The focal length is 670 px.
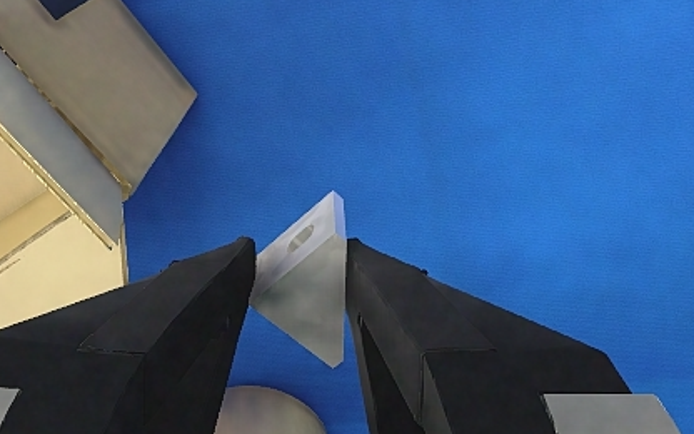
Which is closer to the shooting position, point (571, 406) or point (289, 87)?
point (571, 406)

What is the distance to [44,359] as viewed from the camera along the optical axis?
86mm

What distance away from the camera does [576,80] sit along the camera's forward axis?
0.341 m

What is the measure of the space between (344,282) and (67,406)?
0.082m

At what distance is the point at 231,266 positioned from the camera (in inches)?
5.40

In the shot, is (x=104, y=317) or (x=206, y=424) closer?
(x=104, y=317)

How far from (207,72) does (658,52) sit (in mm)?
229

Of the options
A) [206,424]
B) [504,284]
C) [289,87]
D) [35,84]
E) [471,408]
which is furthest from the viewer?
[504,284]

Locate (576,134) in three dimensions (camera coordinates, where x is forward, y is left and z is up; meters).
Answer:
(0.356, -0.120, 0.044)

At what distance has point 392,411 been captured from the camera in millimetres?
127

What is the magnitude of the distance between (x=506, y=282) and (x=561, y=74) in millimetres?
133

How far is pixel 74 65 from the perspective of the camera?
0.907 ft

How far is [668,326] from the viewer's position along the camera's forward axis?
0.416 m

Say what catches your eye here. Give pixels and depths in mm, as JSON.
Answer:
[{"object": "triangular block", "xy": [311, 247], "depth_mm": 151}]

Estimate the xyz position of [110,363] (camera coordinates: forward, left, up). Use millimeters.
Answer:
(87, 30, -19)

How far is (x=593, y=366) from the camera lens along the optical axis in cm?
9.0

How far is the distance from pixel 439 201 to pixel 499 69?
8.3cm

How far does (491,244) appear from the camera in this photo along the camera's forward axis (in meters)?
0.398
